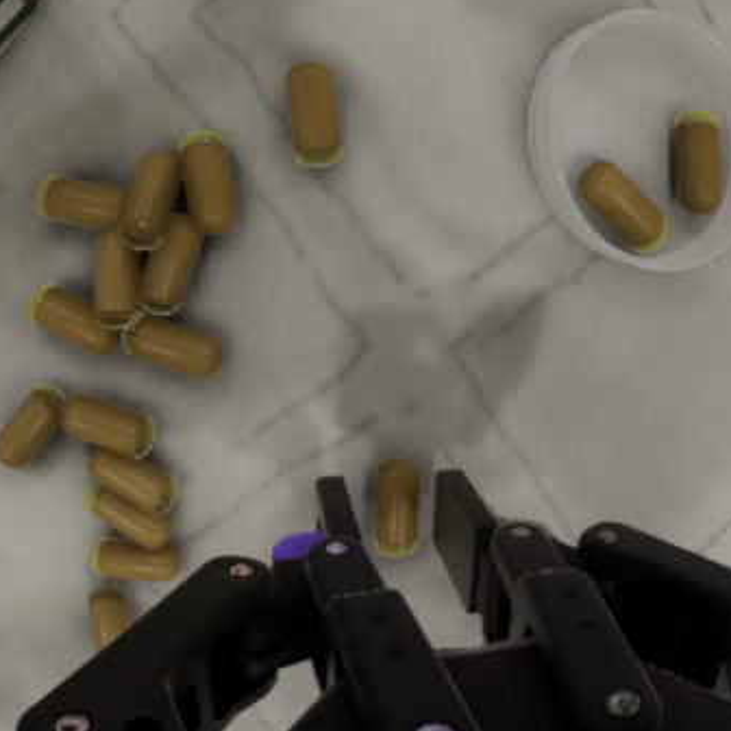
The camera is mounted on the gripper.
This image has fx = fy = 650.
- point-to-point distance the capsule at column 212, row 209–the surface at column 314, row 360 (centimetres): 5
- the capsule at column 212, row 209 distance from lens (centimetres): 16
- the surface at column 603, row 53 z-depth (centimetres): 15
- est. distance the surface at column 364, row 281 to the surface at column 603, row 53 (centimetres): 9
